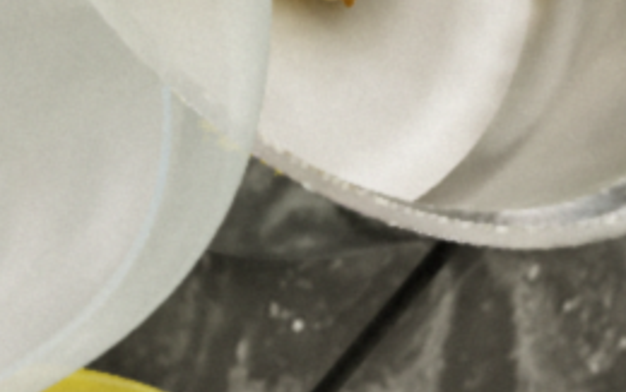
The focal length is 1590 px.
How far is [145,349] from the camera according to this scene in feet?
1.060

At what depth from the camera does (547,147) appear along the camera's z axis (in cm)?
33.4

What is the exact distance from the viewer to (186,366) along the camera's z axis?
0.327 meters

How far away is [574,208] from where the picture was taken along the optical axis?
0.265m

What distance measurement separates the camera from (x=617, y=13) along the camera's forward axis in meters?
0.346

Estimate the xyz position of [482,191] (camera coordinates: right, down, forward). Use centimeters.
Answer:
(3.6, -0.1, 33.8)

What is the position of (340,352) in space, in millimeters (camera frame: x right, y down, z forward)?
(6, 34, 344)

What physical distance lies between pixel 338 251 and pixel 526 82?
0.268 feet

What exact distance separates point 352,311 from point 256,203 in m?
0.084

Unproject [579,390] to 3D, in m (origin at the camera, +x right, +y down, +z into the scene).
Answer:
(0.063, 0.046, 0.372)

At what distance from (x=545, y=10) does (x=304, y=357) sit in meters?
0.099

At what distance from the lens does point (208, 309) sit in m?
0.331

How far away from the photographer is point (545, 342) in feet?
1.214

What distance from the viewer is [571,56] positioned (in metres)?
0.355

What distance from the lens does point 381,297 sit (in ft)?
1.152

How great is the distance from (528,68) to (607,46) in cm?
2.5
